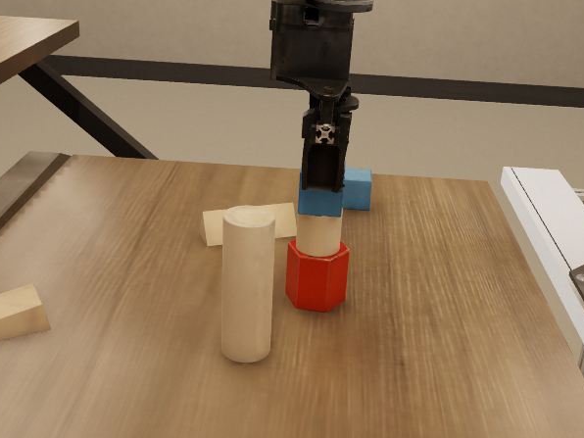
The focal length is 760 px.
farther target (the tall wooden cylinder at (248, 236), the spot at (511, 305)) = The spot at (511, 305)
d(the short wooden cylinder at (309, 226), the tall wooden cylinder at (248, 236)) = 8cm
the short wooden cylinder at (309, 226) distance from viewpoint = 48cm
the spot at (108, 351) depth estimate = 45cm
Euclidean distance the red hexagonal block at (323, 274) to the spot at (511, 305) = 14cm
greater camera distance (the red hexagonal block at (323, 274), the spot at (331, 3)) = The red hexagonal block at (323, 274)
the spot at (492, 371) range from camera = 45cm
